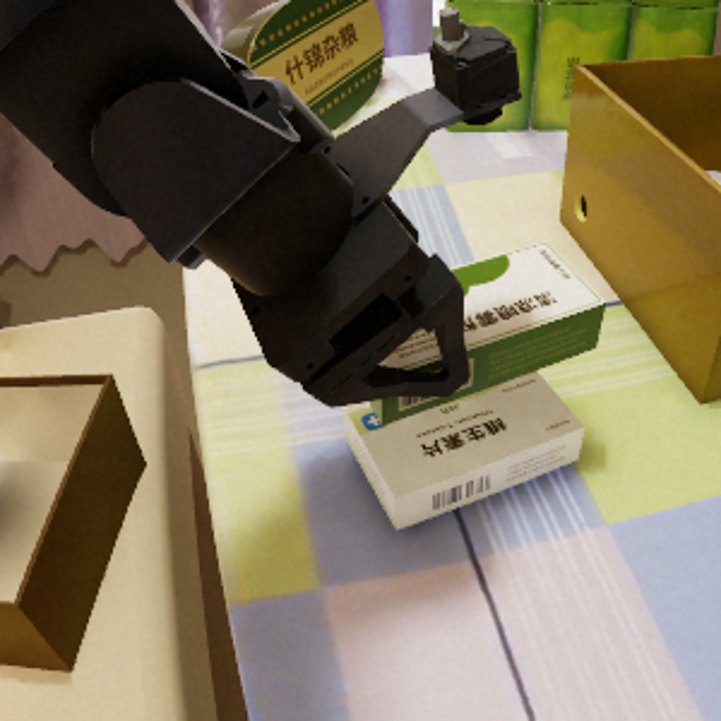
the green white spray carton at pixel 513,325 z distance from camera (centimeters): 34.5
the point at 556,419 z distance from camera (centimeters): 40.8
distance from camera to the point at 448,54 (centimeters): 26.2
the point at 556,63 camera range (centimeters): 64.4
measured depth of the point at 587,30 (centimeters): 62.1
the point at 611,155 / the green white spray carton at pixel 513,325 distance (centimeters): 20.7
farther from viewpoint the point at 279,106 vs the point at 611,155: point at 611,155
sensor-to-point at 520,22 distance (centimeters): 61.9
